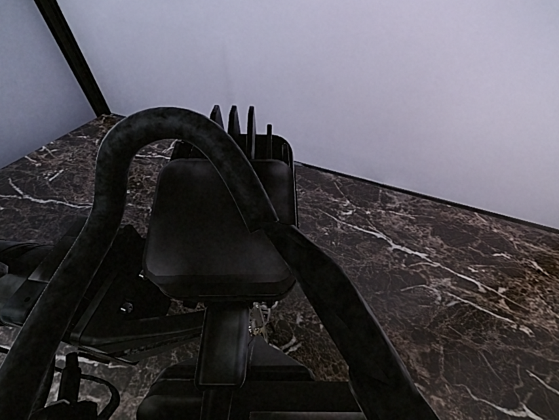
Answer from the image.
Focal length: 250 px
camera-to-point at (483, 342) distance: 13 inches
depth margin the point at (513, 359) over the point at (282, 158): 10 inches
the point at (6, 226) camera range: 17 inches
